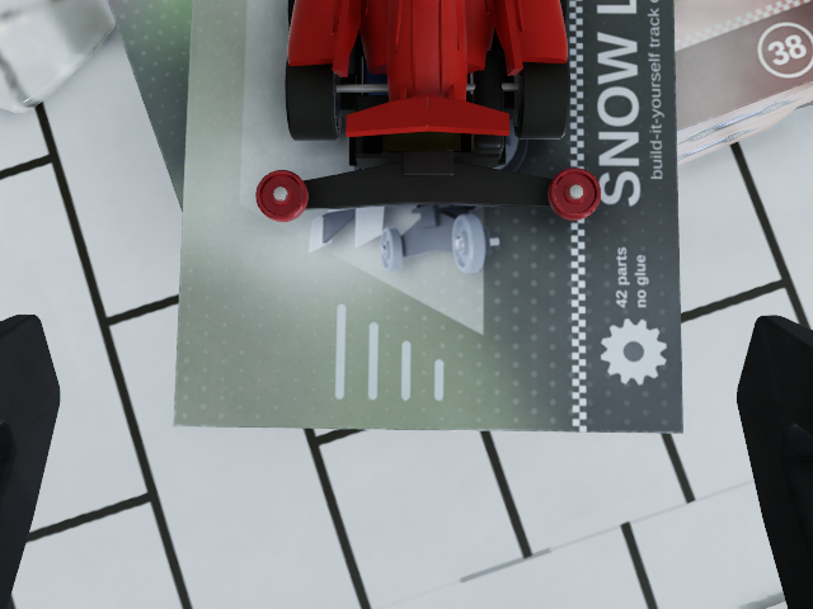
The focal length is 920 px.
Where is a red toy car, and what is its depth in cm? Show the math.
Position in the image: (419, 180)
Edge pixels: (264, 176), (594, 175)
Size in pixels = √((594 - 264)² + (176 - 175)²) = 330 px
Physical size ≈ 8.6 cm
Distance from the camera = focal length · physical size / size in pixels = 920 · 8.6 / 330 = 24.0 cm
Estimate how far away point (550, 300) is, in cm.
25.2
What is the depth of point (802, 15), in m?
0.303
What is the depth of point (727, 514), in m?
0.370
